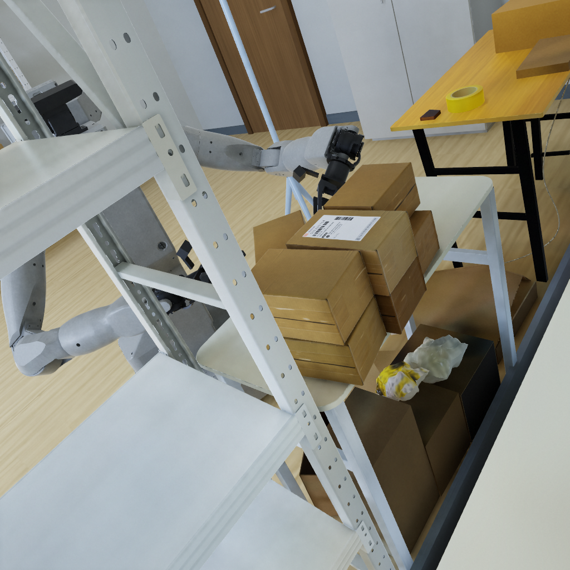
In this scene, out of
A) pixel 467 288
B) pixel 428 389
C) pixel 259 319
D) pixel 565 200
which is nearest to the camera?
pixel 259 319

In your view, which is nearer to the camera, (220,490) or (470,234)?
(220,490)

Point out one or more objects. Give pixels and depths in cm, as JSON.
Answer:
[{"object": "white metal shelf rack", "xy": [183, 434], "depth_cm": 82.3}, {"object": "brown parcel", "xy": [363, 342], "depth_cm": 84.6}]

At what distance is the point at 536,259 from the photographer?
1.874 meters

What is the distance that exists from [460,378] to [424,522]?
1.336 ft

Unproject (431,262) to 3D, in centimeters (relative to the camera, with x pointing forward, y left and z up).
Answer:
(105.5, -31.3, 4.8)

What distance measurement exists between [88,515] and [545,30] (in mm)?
2093

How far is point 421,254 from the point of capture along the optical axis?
1010 mm

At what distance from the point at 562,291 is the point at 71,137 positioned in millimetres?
1800

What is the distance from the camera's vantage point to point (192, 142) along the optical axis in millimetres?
1532

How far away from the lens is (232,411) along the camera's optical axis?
825 mm

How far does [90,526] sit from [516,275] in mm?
1697

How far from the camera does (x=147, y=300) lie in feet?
3.297

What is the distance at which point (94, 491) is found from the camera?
792 mm

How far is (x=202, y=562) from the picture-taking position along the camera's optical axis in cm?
67.9

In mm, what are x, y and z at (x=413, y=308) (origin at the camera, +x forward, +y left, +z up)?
(948, -248, -46)

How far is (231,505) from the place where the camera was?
2.303 ft

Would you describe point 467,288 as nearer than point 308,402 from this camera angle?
No
